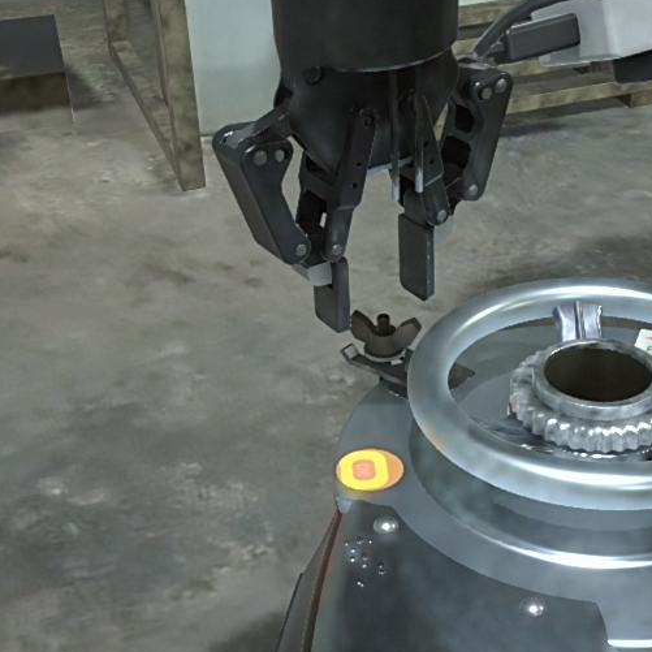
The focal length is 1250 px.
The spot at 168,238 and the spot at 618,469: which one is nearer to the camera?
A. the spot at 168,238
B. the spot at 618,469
B
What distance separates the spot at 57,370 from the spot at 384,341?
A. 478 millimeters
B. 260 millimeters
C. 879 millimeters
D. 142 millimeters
C
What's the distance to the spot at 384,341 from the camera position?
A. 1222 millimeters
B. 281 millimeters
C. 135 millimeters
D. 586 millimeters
D
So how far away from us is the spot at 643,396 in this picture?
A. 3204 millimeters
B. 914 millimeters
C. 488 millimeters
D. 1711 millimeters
C
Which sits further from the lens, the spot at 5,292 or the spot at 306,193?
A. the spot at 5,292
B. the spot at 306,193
A
